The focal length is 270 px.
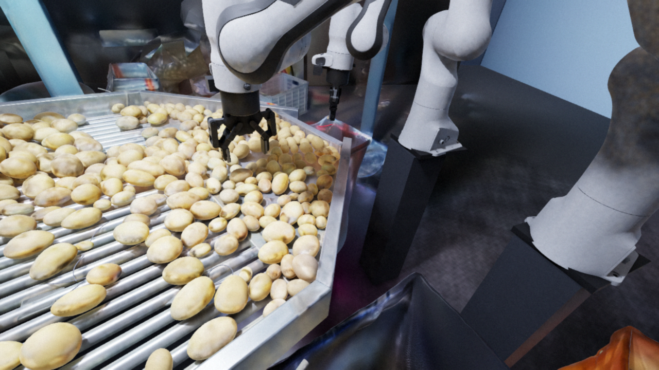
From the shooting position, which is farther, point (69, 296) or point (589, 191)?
point (589, 191)

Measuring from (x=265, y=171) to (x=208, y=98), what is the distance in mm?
499

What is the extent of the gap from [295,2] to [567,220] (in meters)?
0.604

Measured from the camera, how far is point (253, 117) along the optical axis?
578 mm

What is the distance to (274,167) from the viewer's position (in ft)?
2.235

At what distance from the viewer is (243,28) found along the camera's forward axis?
13.61 inches

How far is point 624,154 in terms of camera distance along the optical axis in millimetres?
436

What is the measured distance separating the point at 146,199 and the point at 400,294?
0.527 m

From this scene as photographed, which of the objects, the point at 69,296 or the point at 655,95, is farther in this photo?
the point at 655,95

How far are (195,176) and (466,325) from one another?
2.016 ft

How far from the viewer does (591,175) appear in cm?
48.3

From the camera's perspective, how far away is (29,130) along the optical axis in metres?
0.665

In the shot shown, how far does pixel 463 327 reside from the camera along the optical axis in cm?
47.9

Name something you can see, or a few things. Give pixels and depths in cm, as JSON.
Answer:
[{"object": "potato", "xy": [195, 235], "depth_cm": 47.4}]

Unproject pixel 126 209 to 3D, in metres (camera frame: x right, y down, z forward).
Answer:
(-0.411, 0.050, 0.551)

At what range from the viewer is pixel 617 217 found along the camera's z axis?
46.1 cm

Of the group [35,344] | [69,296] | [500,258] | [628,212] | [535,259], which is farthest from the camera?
[500,258]

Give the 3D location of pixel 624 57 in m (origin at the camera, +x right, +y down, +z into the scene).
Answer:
(0.498, -0.216, 0.459)
